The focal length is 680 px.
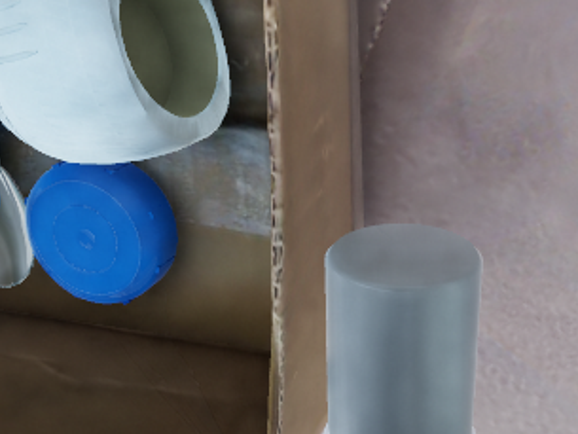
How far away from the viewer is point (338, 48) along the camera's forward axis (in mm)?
169

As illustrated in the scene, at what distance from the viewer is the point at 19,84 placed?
17.2 centimetres

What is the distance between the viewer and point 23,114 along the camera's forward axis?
176 millimetres

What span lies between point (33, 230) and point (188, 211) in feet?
0.166

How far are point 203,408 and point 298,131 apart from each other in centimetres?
10.6

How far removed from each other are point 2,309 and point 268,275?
111 millimetres

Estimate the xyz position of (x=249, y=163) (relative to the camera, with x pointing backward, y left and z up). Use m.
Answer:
(-0.213, 0.012, 0.017)

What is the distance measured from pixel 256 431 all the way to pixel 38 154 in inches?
4.66

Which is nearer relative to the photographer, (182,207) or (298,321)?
(298,321)

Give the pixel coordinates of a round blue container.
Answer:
(120, 226)

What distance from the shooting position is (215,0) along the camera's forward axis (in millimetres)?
198

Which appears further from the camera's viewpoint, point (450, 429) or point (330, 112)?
point (330, 112)

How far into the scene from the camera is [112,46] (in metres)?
0.159

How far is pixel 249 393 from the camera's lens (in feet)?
0.713

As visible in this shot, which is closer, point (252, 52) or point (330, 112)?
point (330, 112)

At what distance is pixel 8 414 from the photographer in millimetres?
221

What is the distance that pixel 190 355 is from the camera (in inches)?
9.40

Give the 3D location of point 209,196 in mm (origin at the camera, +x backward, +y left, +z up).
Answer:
(-223, 24, 7)
